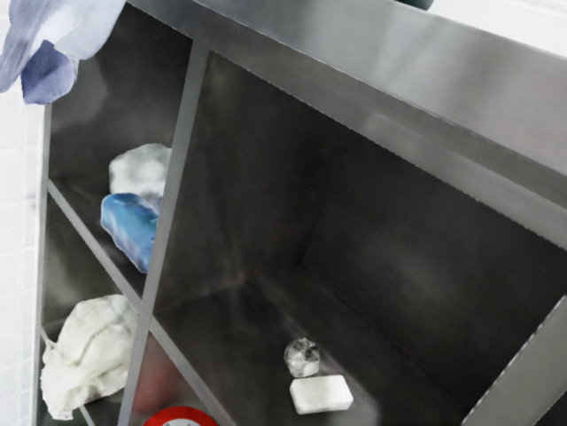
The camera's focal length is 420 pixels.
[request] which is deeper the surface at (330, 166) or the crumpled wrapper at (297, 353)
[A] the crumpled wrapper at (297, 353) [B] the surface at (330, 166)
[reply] B
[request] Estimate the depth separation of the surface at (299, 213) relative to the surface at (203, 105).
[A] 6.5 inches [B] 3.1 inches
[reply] A
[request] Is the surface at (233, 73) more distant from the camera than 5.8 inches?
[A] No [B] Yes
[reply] B
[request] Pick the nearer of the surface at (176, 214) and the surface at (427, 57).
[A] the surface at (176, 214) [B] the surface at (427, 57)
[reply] B
